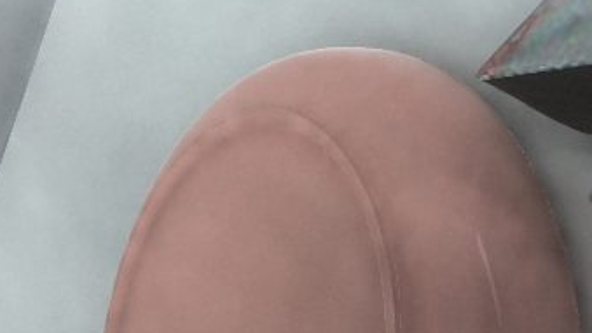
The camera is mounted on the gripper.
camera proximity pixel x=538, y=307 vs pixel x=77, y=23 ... pixel x=538, y=307
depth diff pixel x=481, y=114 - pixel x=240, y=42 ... -115 millimeters
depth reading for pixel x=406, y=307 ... 176 millimeters
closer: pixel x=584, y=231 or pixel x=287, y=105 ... pixel x=584, y=231
